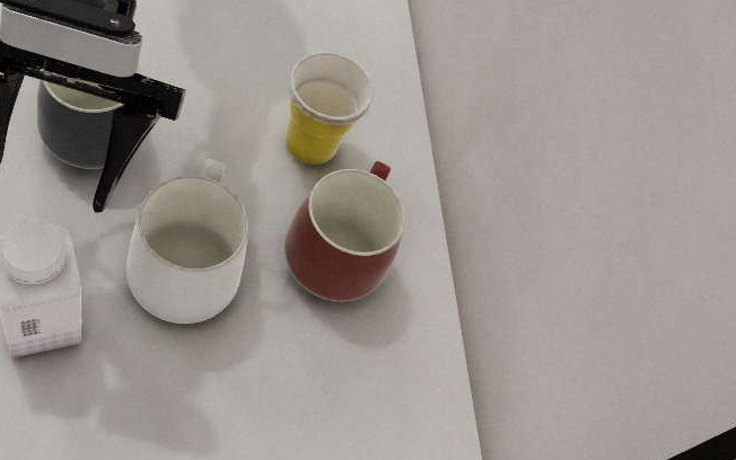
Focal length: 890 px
estimated depth of pixel column 439, row 450 (m): 0.716
the white mug at pixel column 208, row 261 z distance from camera (m): 0.736
3D distance between the yellow paper cups at pixel column 310, row 131 and the red cup at pixel column 347, row 256 (m): 0.138
the paper cup at pixel column 335, row 90 depth estimate (m): 0.802
estimated depth of the yellow paper cups at pixel column 310, row 131 (m): 0.765
est. distance the white mug at pixel column 208, row 261 to the paper cup at pixel column 335, row 90 (m): 0.197
camera range to pixel column 52, row 148 (m): 0.723
